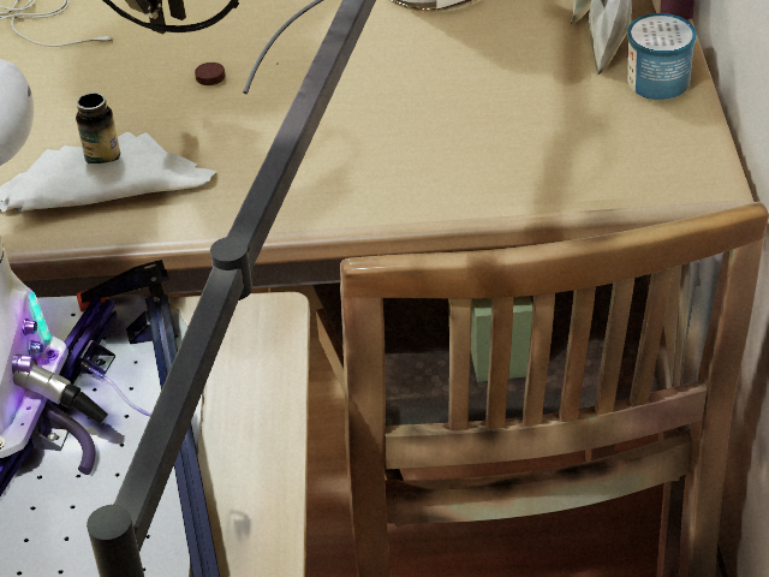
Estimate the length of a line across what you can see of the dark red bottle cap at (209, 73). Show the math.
Real span ~ 4.2 cm
Opposite edges: (194, 73), (225, 73)
Span in pixels = 225 - 194 = 31 px
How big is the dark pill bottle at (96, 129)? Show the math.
Real span ~ 8.9 cm
Opposite edges: (89, 92), (103, 163)
Span in pixels = sqrt((103 - 89)**2 + (163 - 92)**2) = 72 px
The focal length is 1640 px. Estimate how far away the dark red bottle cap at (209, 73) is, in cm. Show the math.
Depth = focal length * real span / span in pixels = 1640 * 4.2 / 31 = 222.2 cm
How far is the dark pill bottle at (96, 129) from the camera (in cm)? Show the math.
Depth = focal length * real span / span in pixels = 1640 * 8.9 / 72 = 202.7 cm
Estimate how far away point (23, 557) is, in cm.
159.4
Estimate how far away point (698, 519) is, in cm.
220.7
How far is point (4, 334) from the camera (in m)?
1.652
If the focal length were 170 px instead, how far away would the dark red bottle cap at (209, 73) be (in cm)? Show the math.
Depth = focal length * real span / span in pixels = 170 * 4.2 / 31 = 23.0 cm
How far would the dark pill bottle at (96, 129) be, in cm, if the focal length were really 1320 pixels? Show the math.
Depth = focal length * real span / span in pixels = 1320 * 8.9 / 72 = 163.2 cm
